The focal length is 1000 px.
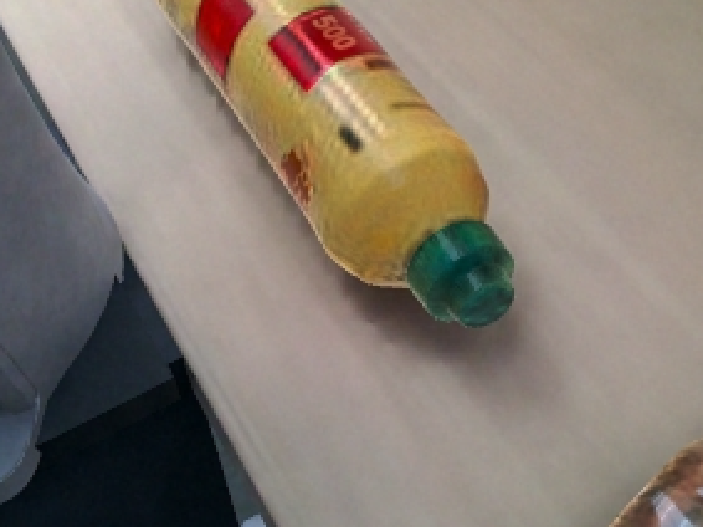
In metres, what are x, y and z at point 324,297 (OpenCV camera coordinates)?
(-0.010, 0.012, 0.350)

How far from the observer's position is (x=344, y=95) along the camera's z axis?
0.33 meters

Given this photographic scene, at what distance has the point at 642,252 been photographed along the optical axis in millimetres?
357

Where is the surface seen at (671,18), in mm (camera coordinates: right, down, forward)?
(137, -105, 438)

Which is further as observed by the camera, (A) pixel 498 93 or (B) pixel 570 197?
(A) pixel 498 93

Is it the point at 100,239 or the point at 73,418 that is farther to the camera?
the point at 100,239

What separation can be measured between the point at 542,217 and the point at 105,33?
0.22 metres

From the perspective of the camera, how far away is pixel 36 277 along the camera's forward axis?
0.30 metres

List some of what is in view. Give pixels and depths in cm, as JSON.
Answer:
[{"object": "yellow bottle", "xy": [356, 190], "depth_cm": 31.5}]

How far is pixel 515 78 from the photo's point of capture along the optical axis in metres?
0.42

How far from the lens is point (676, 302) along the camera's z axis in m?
0.34

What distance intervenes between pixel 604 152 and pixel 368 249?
0.399ft

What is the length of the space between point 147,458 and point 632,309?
18.0 centimetres

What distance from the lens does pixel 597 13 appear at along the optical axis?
443 millimetres

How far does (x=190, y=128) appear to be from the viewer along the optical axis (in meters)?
0.41

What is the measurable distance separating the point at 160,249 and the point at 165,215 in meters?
0.02

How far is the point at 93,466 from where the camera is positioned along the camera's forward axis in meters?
0.35

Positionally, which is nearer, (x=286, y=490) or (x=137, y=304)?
(x=286, y=490)
